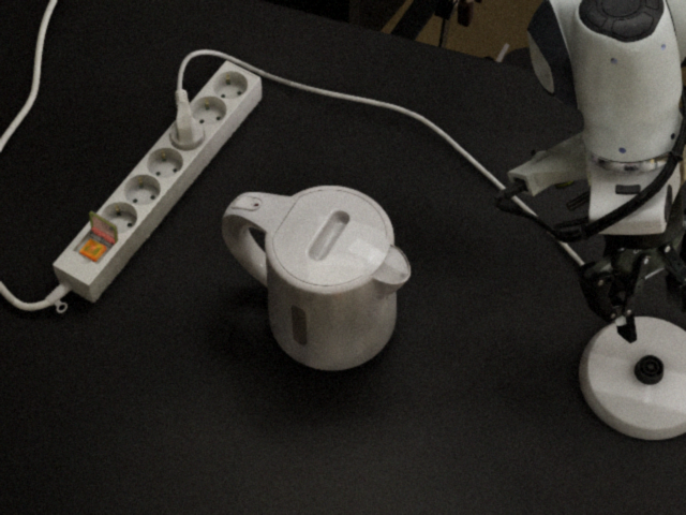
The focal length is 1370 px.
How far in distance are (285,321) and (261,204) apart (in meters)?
0.119

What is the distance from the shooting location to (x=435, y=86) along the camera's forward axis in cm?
159.8

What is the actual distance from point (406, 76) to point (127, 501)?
595mm

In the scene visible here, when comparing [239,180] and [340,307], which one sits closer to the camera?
[340,307]

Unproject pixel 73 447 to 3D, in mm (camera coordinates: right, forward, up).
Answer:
(-268, 1366, -189)

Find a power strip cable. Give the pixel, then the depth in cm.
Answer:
(31,101), 157.7 cm

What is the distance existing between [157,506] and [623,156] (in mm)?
559

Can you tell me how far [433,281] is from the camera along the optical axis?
1.465 meters

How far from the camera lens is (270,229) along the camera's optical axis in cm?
131.2

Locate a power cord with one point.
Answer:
[180, 72]

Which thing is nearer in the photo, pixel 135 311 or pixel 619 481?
pixel 619 481

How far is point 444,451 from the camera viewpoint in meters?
1.366

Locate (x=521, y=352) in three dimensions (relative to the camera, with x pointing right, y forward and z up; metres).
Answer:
(0.185, 1.422, -0.098)

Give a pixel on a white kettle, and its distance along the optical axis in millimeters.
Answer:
(321, 324), 1324 millimeters

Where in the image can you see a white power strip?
(132, 218)

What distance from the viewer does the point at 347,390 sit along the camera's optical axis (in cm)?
140.0

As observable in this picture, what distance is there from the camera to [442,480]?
1.350 m

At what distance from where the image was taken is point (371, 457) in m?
1.362

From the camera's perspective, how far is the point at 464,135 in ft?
5.125

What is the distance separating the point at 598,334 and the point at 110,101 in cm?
61.5
